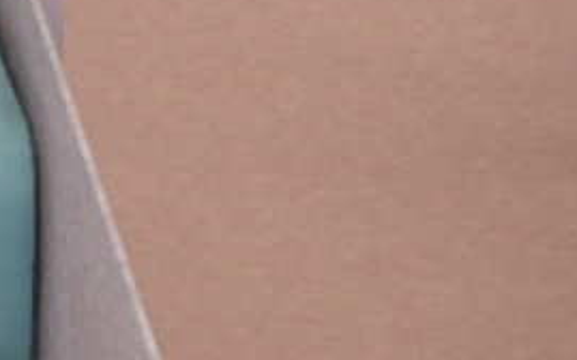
Report the depth value at pixel (530,221).
(A) 1.41 m
(B) 3.97 m
(C) 6.67 m
(D) 2.36 m

B

Give the depth of pixel (402,253) relative to the camera.
(A) 1.94 m
(B) 0.48 m
(C) 3.91 m
(D) 0.97 m

C

Pixel (209,290) is how far from the camera?
(A) 2.51 m
(B) 3.84 m

B

What's the range from the camera to pixel (535,236)?
(A) 2.64 m
(B) 8.84 m
(C) 5.91 m
(D) 3.95 m

D

Checking: how far is pixel (204,279) from pixel (558,249)?
(A) 0.57 m
(B) 0.17 m
(C) 0.09 m
(D) 0.31 m

D

